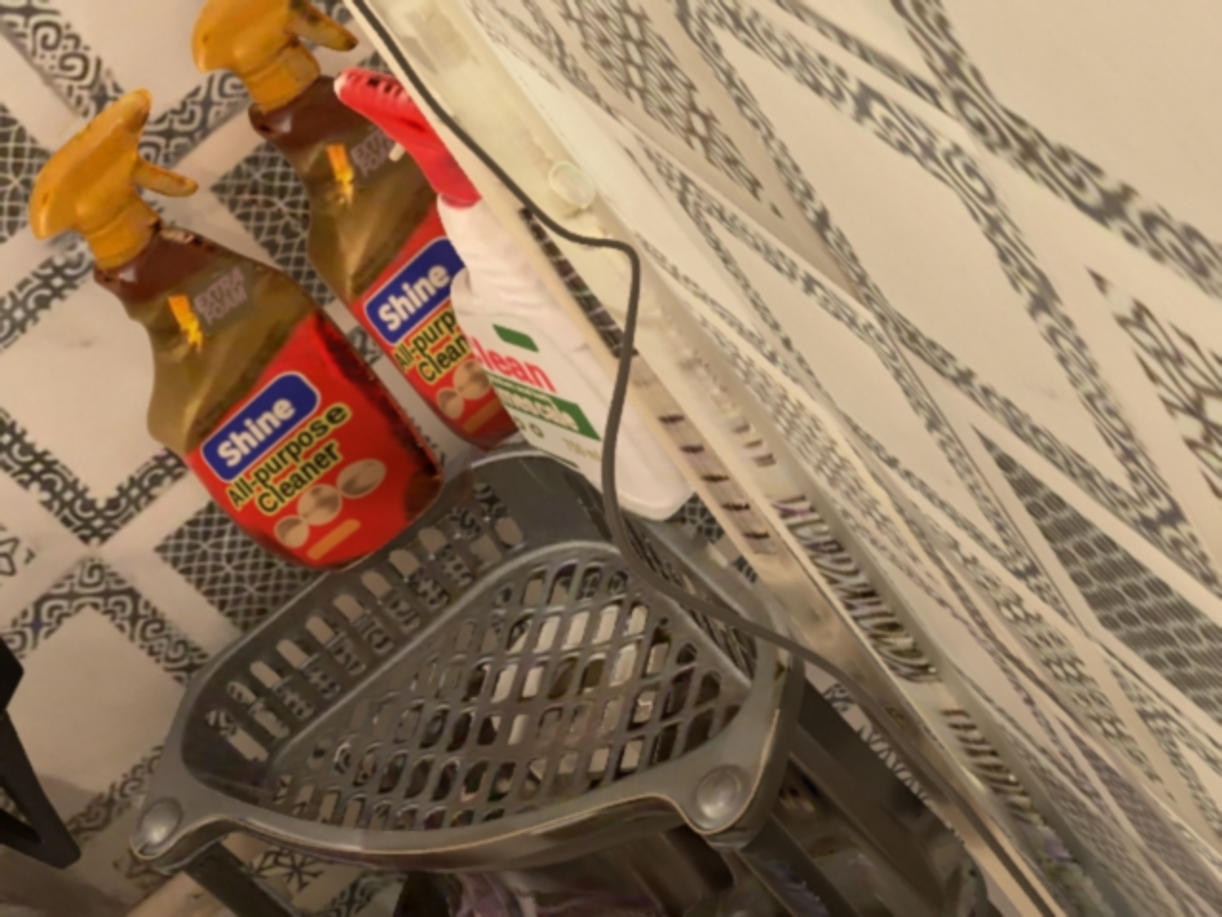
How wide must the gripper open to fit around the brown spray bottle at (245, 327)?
9.7 centimetres
